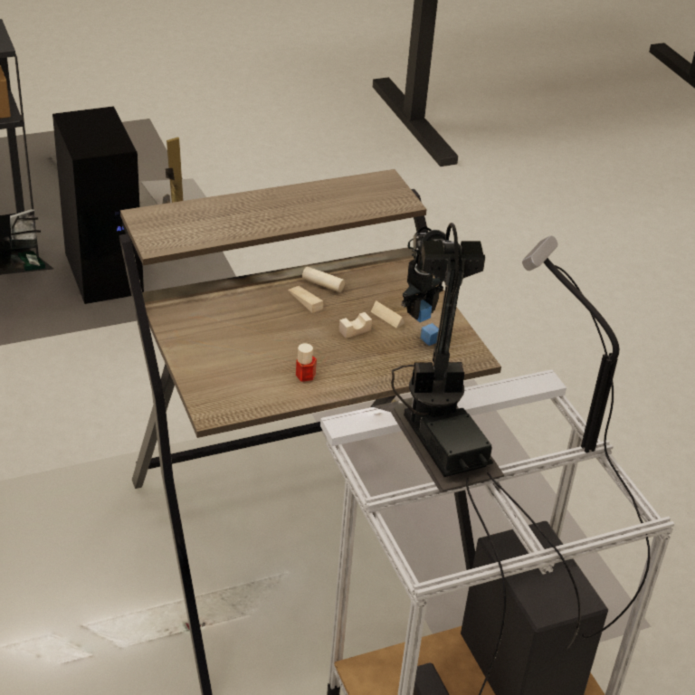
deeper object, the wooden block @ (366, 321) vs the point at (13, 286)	the point at (13, 286)
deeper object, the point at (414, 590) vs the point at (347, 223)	the point at (347, 223)
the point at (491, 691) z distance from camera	2.60 m
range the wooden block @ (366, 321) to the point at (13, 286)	1.66 m
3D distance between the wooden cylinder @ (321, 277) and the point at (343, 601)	0.69 m
